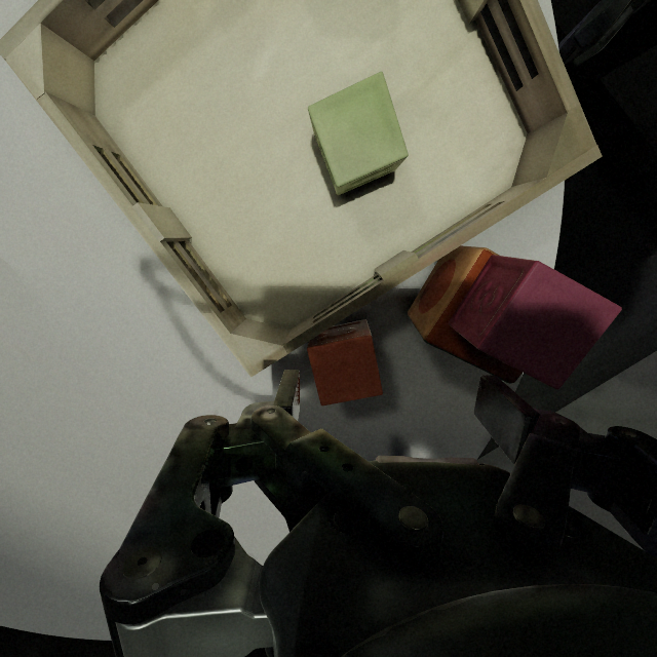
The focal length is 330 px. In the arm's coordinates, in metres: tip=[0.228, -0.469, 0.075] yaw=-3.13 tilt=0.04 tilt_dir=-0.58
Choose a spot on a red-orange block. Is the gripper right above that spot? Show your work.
Red-orange block: pixel (350, 357)
Going straight down, the gripper lands at: (363, 313)
Offset right in the image: about -0.013 m
Offset up in the image: about -0.025 m
Image right, in the arm's axes = (cos(yaw), sin(yaw)) = (cos(-3.13), sin(-3.13)) = (-1.000, -0.012)
Image up, in the arm's axes = (-sin(yaw), cos(yaw)) = (0.012, -1.000)
Move = offset right * image right + offset up * image up = -0.013 * (-1.000, -0.012) + (-0.025) * (0.012, -1.000) = (0.013, 0.025) m
Target = tip + move = (0.228, -0.469) + (0.013, 0.025) = (0.241, -0.444) m
Distance to move = sqrt(0.013^2 + 0.025^2) = 0.028 m
Lined up (within 0.02 m)? 0.028 >= 0.02, so no
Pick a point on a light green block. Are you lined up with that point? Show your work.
Light green block: pixel (363, 118)
Going straight down, the gripper lands at: (363, 313)
Offset right in the image: about -0.012 m
Offset up in the image: about 0.144 m
Image right, in the arm's axes = (cos(yaw), sin(yaw)) = (cos(-3.13), sin(-3.13)) = (-1.000, -0.012)
Image up, in the arm's axes = (-sin(yaw), cos(yaw)) = (0.012, -1.000)
Move = offset right * image right + offset up * image up = -0.012 * (-1.000, -0.012) + 0.144 * (0.012, -1.000) = (0.014, -0.144) m
Target = tip + move = (0.228, -0.469) + (0.014, -0.144) = (0.242, -0.613) m
Distance to move = sqrt(0.014^2 + (-0.144)^2) = 0.145 m
Lined up (within 0.02 m)? 0.145 >= 0.02, so no
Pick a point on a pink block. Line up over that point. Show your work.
Pink block: pixel (557, 319)
Going straight down, the gripper lands at: (363, 313)
Offset right in the image: about 0.089 m
Offset up in the image: about 0.031 m
Image right, in the arm's axes = (cos(yaw), sin(yaw)) = (cos(-3.13), sin(-3.13)) = (-1.000, -0.012)
Image up, in the arm's axes = (-sin(yaw), cos(yaw)) = (0.012, -1.000)
Move = offset right * image right + offset up * image up = 0.089 * (-1.000, -0.012) + 0.031 * (0.012, -1.000) = (-0.089, -0.032) m
Target = tip + move = (0.228, -0.469) + (-0.089, -0.032) = (0.139, -0.501) m
Distance to move = sqrt((-0.089)^2 + (-0.032)^2) = 0.095 m
Lined up before moving (within 0.02 m)? 0.095 >= 0.02, so no
